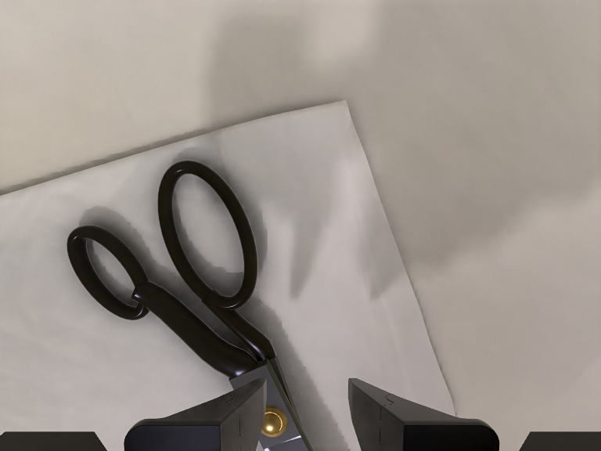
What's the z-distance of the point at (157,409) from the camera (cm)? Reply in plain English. The point at (157,409) sits about 22.7 cm away.
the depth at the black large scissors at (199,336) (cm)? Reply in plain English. About 20.7 cm from the camera.
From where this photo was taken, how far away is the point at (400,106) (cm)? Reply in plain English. Estimated at 20.9 cm.
